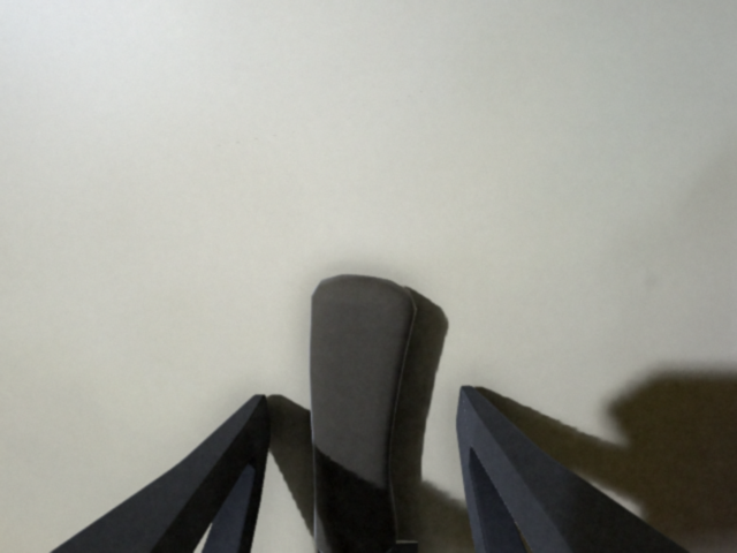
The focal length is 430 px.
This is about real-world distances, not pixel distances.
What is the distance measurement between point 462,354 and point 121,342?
0.290ft

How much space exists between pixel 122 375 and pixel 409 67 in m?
0.10

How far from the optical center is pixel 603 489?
122 millimetres

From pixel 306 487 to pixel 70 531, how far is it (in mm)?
70

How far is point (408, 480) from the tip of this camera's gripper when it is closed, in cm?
2.7

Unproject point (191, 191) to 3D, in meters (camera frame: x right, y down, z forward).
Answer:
(-0.042, -0.020, 0.103)

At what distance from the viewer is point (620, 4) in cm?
9.5

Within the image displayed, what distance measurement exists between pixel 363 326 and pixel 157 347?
57 mm

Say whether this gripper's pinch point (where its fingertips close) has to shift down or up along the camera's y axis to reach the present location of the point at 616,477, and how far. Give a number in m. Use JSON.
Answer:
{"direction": "down", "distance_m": 0.022}

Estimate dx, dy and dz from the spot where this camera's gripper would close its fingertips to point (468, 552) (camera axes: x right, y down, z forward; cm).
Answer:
(3.1, 4.6, 1.2)

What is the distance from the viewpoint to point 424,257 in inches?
4.22

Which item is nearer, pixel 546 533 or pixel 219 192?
pixel 546 533

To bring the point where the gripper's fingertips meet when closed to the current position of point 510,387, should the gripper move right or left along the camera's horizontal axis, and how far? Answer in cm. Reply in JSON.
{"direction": "right", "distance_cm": 3.9}

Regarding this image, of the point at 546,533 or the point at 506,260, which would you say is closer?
the point at 546,533

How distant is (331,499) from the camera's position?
10.4 centimetres

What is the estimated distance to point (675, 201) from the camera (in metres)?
0.10

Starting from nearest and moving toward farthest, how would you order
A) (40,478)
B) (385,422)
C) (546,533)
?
(546,533) < (385,422) < (40,478)

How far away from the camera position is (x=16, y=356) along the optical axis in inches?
4.43

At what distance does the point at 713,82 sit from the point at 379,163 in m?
0.08

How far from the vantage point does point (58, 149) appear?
0.10 metres

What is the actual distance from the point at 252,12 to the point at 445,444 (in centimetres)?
11.6

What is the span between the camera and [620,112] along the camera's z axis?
0.10 m

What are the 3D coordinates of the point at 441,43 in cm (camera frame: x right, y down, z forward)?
(1.6, -5.2, 9.7)

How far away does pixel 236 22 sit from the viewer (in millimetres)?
95

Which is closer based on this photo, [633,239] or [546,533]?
[546,533]

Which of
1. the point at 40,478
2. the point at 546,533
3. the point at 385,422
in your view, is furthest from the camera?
the point at 40,478

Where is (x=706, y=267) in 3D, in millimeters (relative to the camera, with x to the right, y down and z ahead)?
(84, -2, 108)
